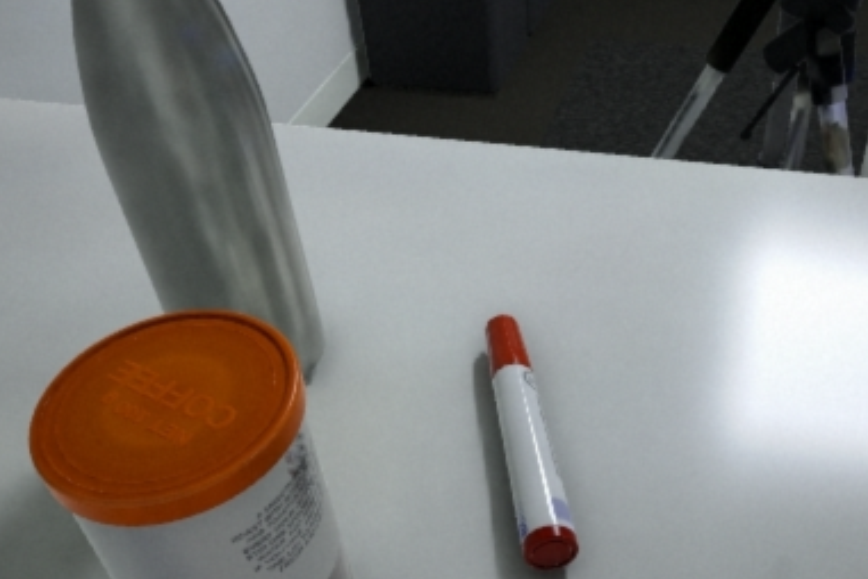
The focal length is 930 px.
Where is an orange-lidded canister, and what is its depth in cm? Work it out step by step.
Location: (194, 427)
Opposite edges: (43, 480), (296, 354)
Size in the image = √((296 - 43)² + (480 - 354)²) = 283 px
Physical size ≈ 7.4 cm
Distance = focal length · physical size / size in the image = 930 · 7.4 / 283 = 24.3 cm
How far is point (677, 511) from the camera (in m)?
0.379
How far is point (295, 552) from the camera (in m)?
0.277
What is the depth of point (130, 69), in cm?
33.3
